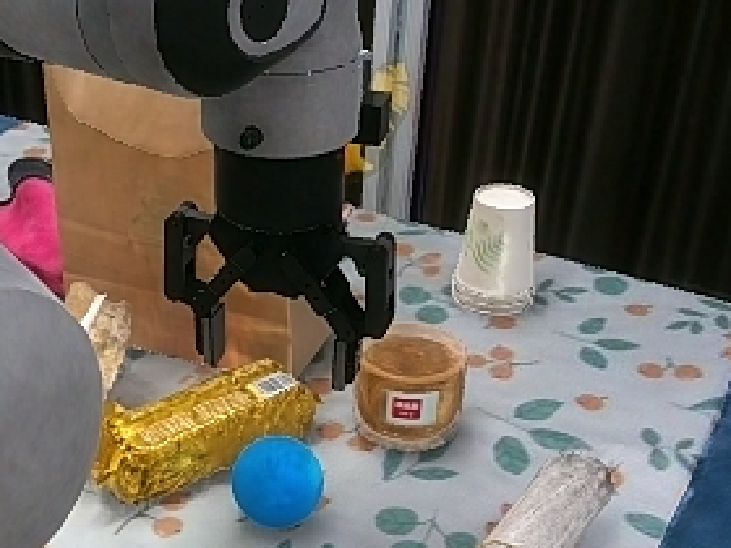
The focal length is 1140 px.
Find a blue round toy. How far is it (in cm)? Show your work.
Position in the image: (270, 484)
Edge pixels: (233, 481), (323, 481)
Apparent size = 323 - 233 = 90 px
True size ≈ 6.0 cm
Distance from the camera = focal length × true size / apparent size = 1140 × 6.0 / 90 = 76.0 cm
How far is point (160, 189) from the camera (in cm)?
86.6
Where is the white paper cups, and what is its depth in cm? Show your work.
Position in the image: (481, 259)
Edge pixels: (493, 185), (493, 300)
Apparent size = 300 - 185 = 115 px
True size ≈ 10.2 cm
Distance from the camera = focal length × true size / apparent size = 1140 × 10.2 / 115 = 101.1 cm
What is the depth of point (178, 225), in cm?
68.1
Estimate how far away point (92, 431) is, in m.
0.305
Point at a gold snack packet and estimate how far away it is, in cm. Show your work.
Position in the image: (155, 465)
Edge pixels: (190, 389), (220, 469)
Apparent size = √((220 - 190)² + (469 - 389)²) = 85 px
True size ≈ 6.2 cm
Distance from the camera = focal length × true size / apparent size = 1140 × 6.2 / 85 = 83.2 cm
